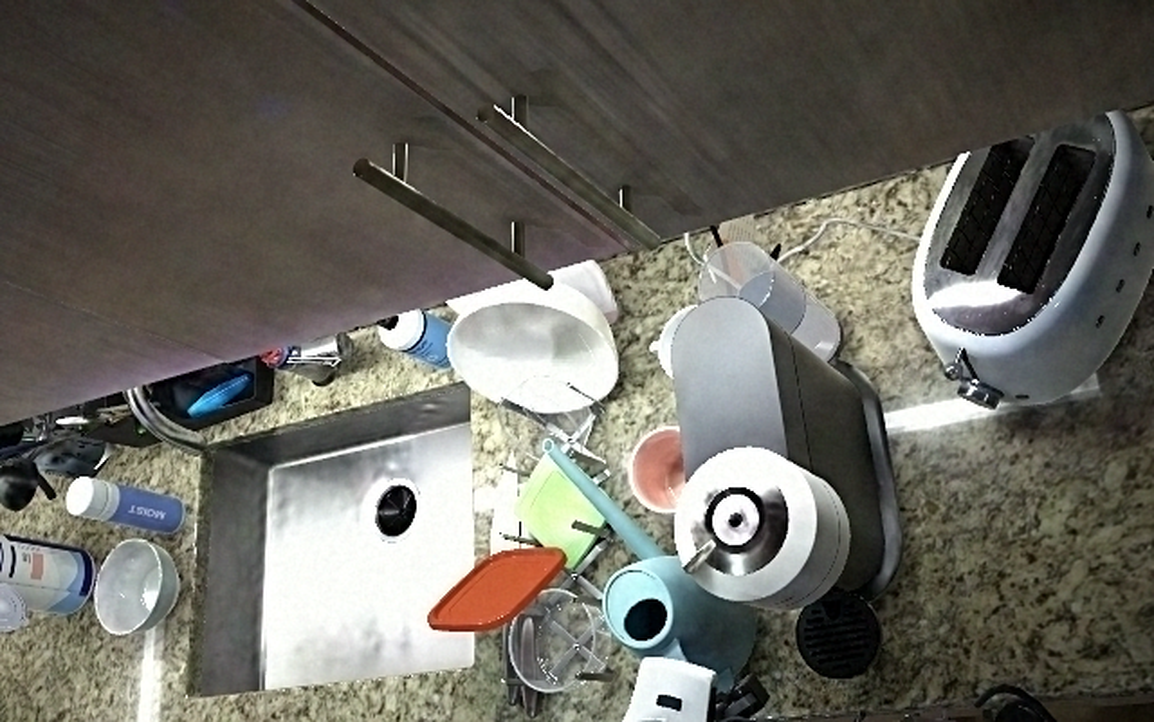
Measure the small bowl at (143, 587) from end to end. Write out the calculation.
Actual size ≈ 14.8 cm
Endpoints: (100, 622), (168, 554)
Apparent size = √((168 − 100)² + (622 − 554)²) = 96 px
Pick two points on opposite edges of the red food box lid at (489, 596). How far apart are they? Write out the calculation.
Actual size ≈ 16.5 cm
Endpoints: (448, 631), (547, 547)
Apparent size = √((547 − 448)² + (631 − 547)²) = 130 px
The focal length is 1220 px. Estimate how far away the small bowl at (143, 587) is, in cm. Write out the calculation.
Distance from the camera = focal length × actual size ÷ apparent size = 1220 × 14.8 ÷ 96 = 188.1 cm
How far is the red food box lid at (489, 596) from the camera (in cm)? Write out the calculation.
Distance from the camera = focal length × actual size ÷ apparent size = 1220 × 16.5 ÷ 130 = 154.8 cm
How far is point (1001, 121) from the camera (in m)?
0.749
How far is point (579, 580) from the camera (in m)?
1.504
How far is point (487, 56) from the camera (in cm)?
66.0
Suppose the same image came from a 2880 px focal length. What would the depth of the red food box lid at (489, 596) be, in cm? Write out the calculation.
Distance from the camera = focal length × actual size ÷ apparent size = 2880 × 16.5 ÷ 130 = 365.5 cm
